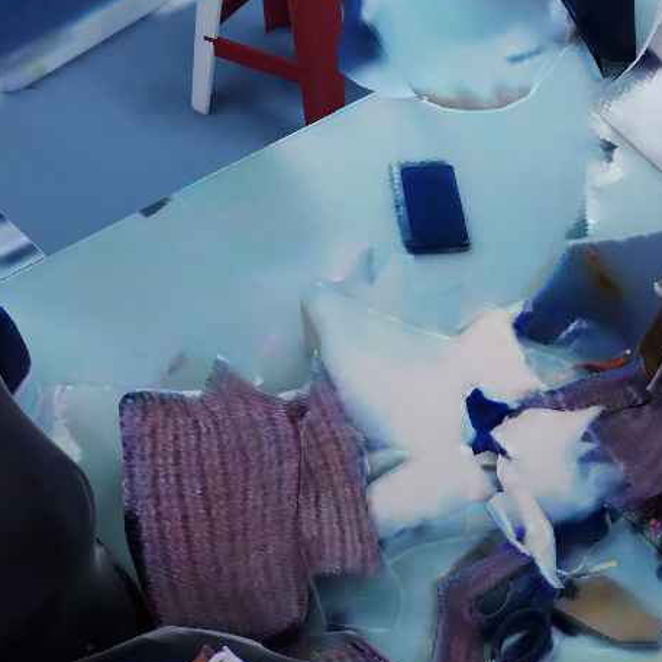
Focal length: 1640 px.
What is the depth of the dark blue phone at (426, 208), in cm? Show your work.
Physical size: about 6.3 cm
Edge pixels: (407, 212), (460, 202)
Apparent size = sqrt((460 - 407)^2 + (212 - 202)^2) = 54 px
Depth = focal length * physical size / apparent size = 1640 * 6.3 / 54 = 191.3 cm
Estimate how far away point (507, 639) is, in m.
1.461
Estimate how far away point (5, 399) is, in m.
1.515
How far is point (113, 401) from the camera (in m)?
1.693
